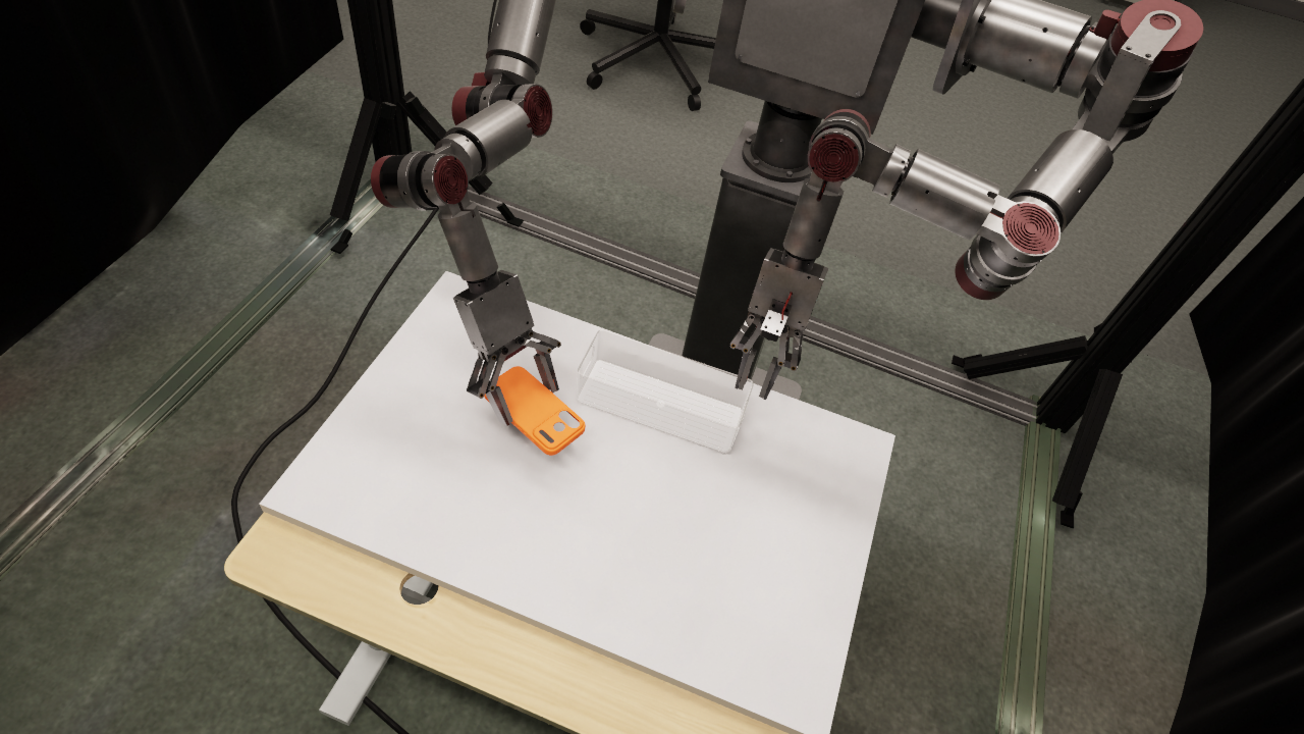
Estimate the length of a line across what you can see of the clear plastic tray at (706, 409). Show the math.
True span: about 11.9 cm
Opposite edges: (649, 427), (674, 353)
Span in the image = sqrt((674 - 649)^2 + (427 - 353)^2) = 78 px
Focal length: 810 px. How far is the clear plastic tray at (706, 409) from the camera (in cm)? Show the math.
Depth = focal length * true span / span in the image = 810 * 11.9 / 78 = 123.6 cm
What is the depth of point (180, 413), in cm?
191.6
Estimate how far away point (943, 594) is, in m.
1.86
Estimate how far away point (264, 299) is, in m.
2.14
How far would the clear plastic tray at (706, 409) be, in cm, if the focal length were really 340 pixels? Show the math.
Depth = focal length * true span / span in the image = 340 * 11.9 / 78 = 51.9 cm
